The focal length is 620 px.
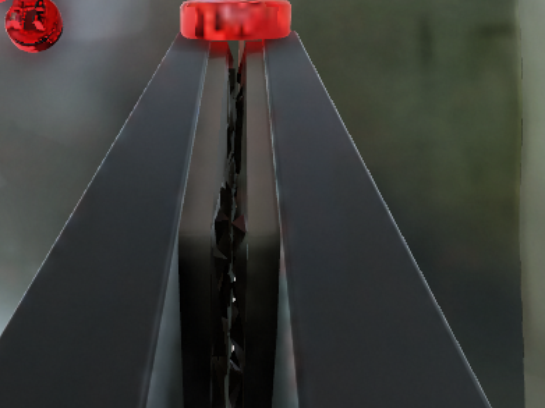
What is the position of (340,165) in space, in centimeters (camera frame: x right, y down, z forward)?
(0.4, -0.3, 4.4)

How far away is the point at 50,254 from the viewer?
1.31 inches

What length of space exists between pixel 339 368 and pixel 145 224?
0.049 feet

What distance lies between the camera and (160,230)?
0.118 ft

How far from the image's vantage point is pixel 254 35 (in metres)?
0.070

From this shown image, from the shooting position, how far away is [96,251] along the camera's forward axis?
0.110 feet

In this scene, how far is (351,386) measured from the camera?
0.086 ft

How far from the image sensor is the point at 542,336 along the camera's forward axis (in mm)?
132

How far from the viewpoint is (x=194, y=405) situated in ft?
0.141

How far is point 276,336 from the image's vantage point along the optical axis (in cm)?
3.9

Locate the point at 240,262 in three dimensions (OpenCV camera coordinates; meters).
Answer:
(-0.002, 0.004, 0.039)

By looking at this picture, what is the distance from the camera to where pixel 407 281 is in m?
0.033

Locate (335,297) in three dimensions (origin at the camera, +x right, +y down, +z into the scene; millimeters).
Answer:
(3, 5, 31)
